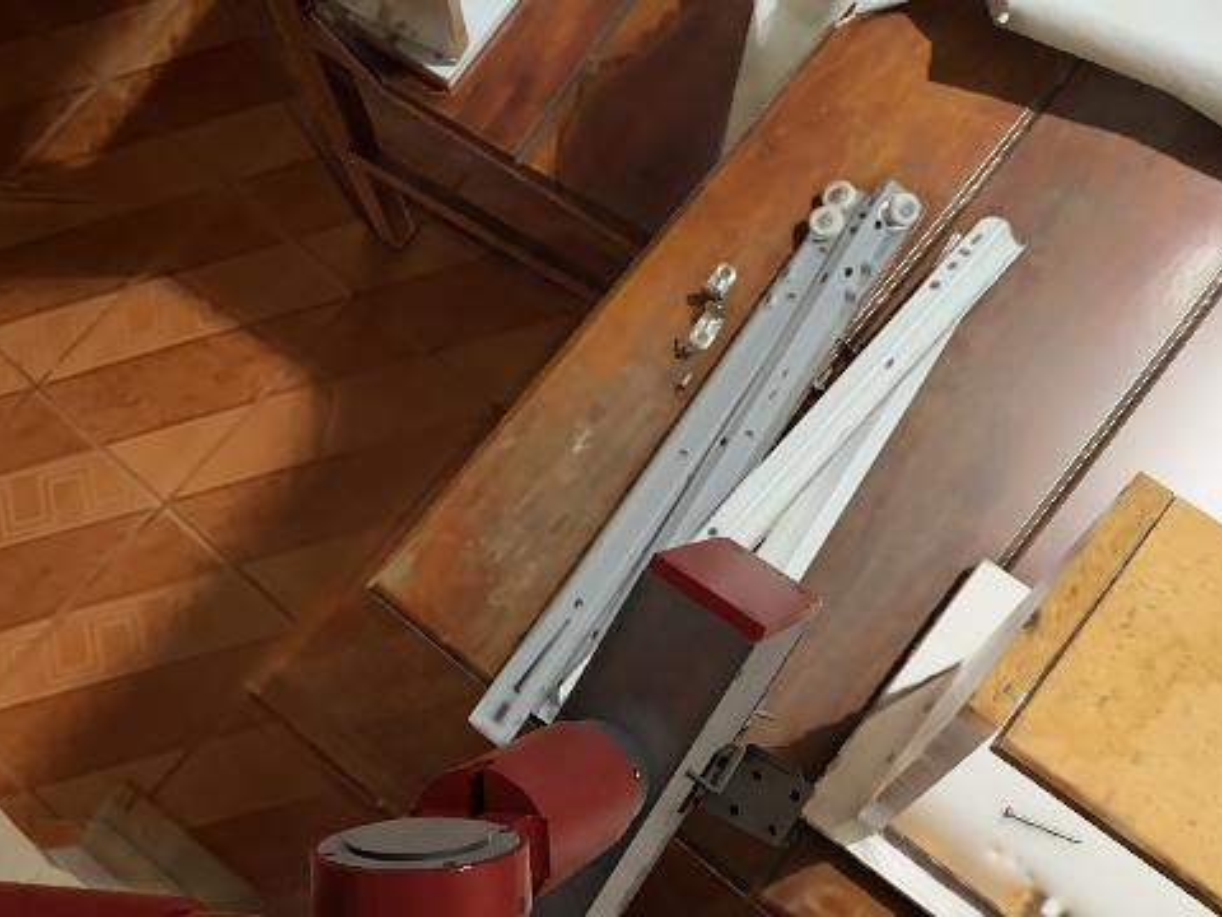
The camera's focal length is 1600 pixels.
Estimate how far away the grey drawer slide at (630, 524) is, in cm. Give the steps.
Actual size ≈ 35.8 cm
Endpoints: (487, 738), (856, 189)
Size in the image = √((856 - 487)² + (738 - 189)²) = 661 px
Depth = focal length × actual size / size in the image = 1600 × 35.8 / 661 = 86.7 cm
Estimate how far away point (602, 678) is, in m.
0.530
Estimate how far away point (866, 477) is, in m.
0.843
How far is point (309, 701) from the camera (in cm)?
164.8
